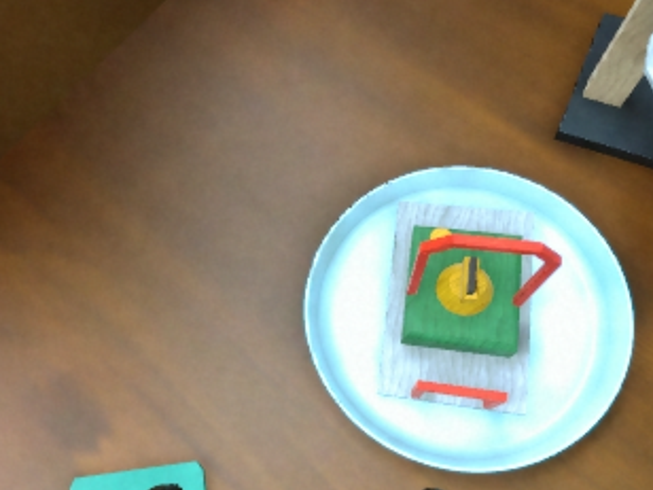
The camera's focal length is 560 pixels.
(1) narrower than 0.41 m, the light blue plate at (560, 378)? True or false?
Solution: true
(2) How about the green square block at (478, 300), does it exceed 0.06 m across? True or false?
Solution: true
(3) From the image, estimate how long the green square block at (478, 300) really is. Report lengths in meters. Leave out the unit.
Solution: 0.128
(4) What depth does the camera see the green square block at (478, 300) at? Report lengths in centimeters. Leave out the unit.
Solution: 31.6
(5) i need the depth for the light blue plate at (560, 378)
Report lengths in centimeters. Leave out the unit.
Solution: 33.0
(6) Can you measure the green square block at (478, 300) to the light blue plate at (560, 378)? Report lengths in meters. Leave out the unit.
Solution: 0.072
